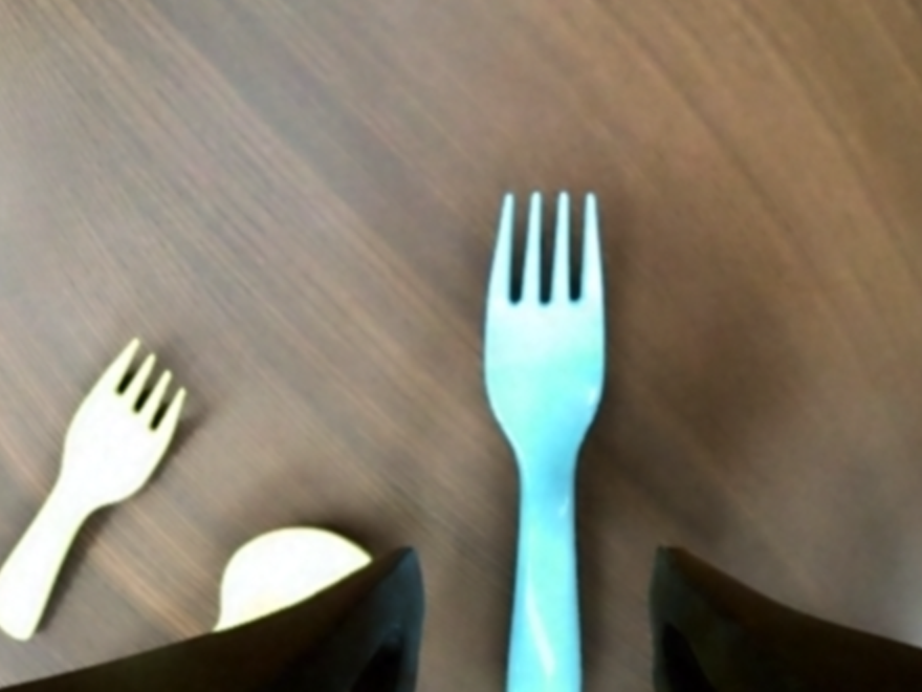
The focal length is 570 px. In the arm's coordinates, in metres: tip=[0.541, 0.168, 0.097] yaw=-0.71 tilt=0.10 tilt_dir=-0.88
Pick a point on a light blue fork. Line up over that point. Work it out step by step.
Light blue fork: at (544, 339)
Where the gripper would land: (524, 491)
Offset right in the image ≈ 0.005 m
Offset up in the image ≈ 0.033 m
Image right, in the arm's axes = (cos(yaw), sin(yaw)) = (cos(-0.71), sin(-0.71)) = (0.758, -0.652)
Image up, in the arm's axes = (-sin(yaw), cos(yaw)) = (0.652, 0.758)
Move = offset right × image right + offset up × image up = 0.005 × (0.758, -0.652) + 0.033 × (0.652, 0.758) = (0.025, 0.022) m
New position = tip + move = (0.541, 0.168) + (0.025, 0.022) = (0.566, 0.190) m
Distance to move = √(0.025² + 0.022²) = 0.033 m
Lined up to begin with (within 0.02 m)? 0.033 ≥ 0.02, so no
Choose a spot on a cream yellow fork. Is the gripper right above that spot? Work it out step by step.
Cream yellow fork: at (90, 475)
Where the gripper would land: (524, 491)
Offset right in the image ≈ -0.113 m
Offset up in the image ≈ 0.000 m
Image right, in the arm's axes = (cos(yaw), sin(yaw)) = (cos(-0.71), sin(-0.71)) = (0.758, -0.652)
Image up, in the arm's axes = (-sin(yaw), cos(yaw)) = (0.652, 0.758)
Move = offset right × image right + offset up × image up = -0.113 × (0.758, -0.652) + 0.000 × (0.652, 0.758) = (-0.086, 0.074) m
New position = tip + move = (0.541, 0.168) + (-0.086, 0.074) = (0.455, 0.242) m
Distance to move = √((-0.086)² + 0.074²) = 0.113 m
Lined up (within 0.02 m)? 0.113 ≥ 0.02, so no
